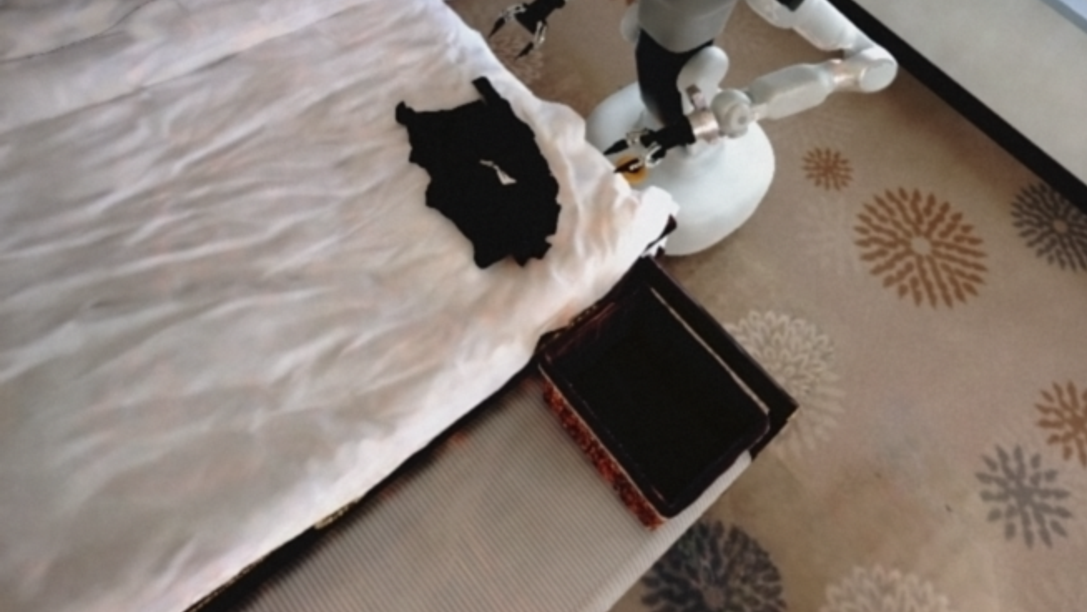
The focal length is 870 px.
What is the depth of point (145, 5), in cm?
209.0
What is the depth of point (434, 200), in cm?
198.0
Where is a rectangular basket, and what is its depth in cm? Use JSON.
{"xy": [639, 414], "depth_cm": 197.0}
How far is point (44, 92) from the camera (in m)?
1.951
